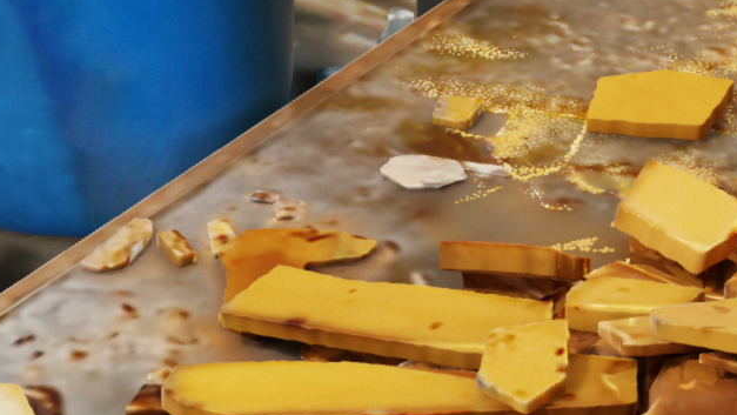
<question>How far is the wide golden-brown bar at (426, 314) from where the picture was taken? A rough figure will do.</question>
<answer>About 45 inches</answer>
<question>Is the long golden-brown bar at (313, 408) set back farther from the camera than the surface at (708, 86)? Reply YES or NO.</question>
<answer>NO</answer>
<question>How far is the wide golden-brown bar at (426, 314) from the long golden-brown bar at (313, 408)? A rough figure will do.</question>
<answer>About 3 inches</answer>
<question>What depth would a depth sensor at the camera report for the orange-brown square slab at (464, 250)? A rough figure will do.</question>
<answer>About 46 inches</answer>
